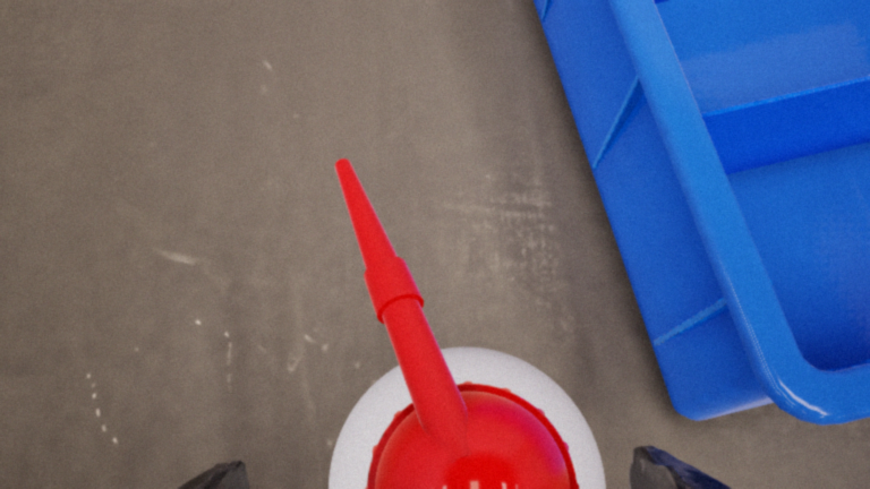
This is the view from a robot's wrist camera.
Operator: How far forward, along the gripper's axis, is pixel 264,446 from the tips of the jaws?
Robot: That'd be 6.1 cm.
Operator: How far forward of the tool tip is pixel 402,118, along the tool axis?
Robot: 16.8 cm forward.
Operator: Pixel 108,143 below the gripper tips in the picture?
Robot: No.
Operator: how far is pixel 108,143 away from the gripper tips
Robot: About 21.2 cm straight-line.
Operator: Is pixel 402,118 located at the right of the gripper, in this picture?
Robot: no
